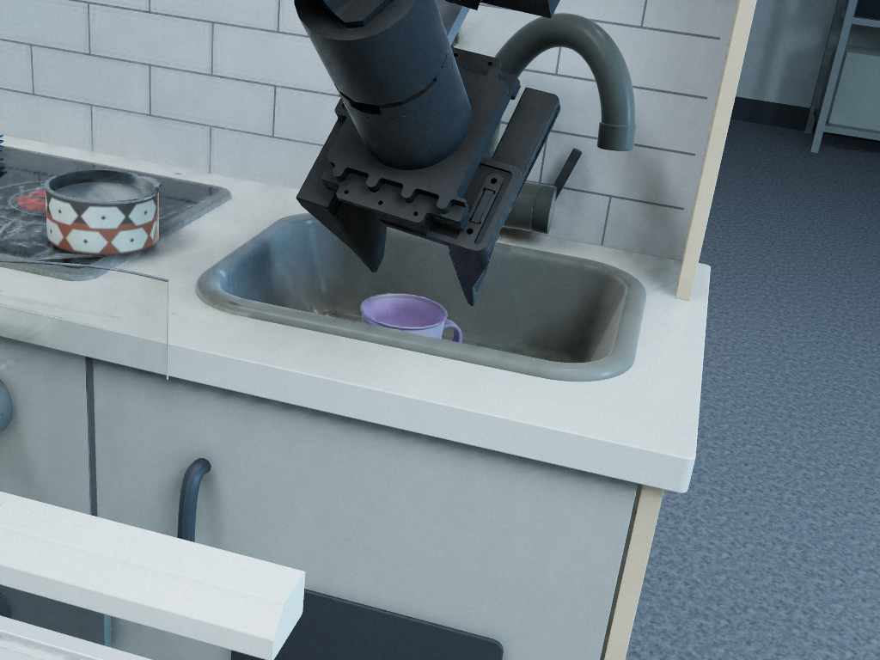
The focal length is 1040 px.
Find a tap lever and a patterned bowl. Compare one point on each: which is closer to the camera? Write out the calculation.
Tap lever: pixel (545, 198), depth ~ 67.2 cm
Patterned bowl: pixel (98, 228), depth ~ 57.8 cm
Compare the depths: 57.8 < 67.2
Closer to the camera: patterned bowl
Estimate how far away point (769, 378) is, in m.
2.106
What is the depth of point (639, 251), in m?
0.709
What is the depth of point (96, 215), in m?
0.575
